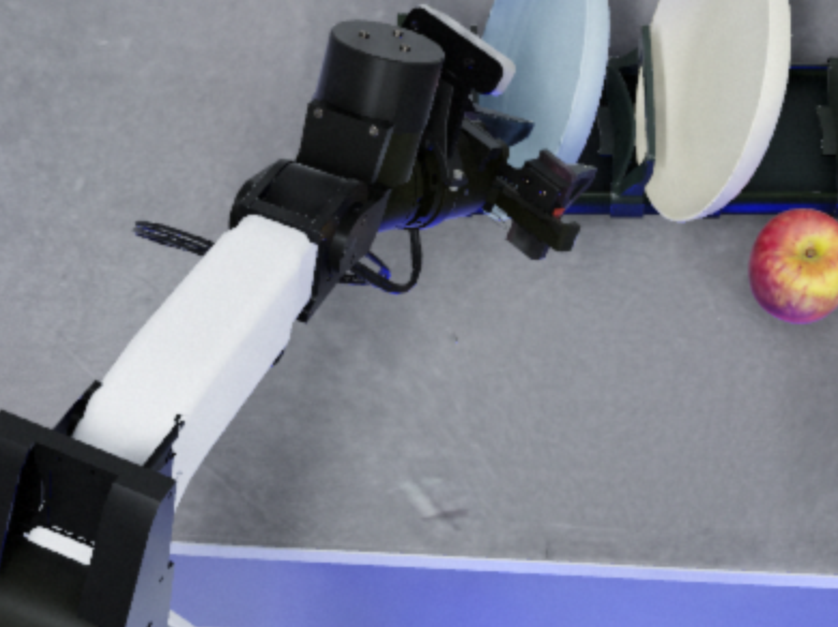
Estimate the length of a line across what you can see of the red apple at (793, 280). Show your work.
Actual size ~ 7.5 cm
Opposite edges: (775, 317), (827, 215)
Size in pixels = sqrt((827 - 775)**2 + (317 - 215)**2) = 114 px
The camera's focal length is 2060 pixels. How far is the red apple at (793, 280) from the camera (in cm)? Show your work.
Distance = focal length * actual size / size in pixels = 2060 * 7.5 / 114 = 135.5 cm
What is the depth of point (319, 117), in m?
1.08
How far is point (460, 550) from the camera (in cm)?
130.8
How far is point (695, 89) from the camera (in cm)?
140.1
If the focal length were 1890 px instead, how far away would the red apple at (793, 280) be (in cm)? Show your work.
Distance = focal length * actual size / size in pixels = 1890 * 7.5 / 114 = 124.3 cm
